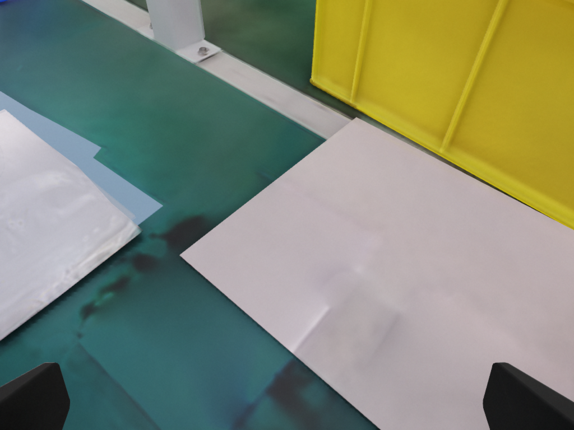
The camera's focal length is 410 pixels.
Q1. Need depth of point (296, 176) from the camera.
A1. 319 mm

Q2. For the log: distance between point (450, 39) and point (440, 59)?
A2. 16 mm

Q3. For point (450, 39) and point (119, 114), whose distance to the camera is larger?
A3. Point (119, 114)

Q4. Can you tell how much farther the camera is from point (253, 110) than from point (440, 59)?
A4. 72 mm

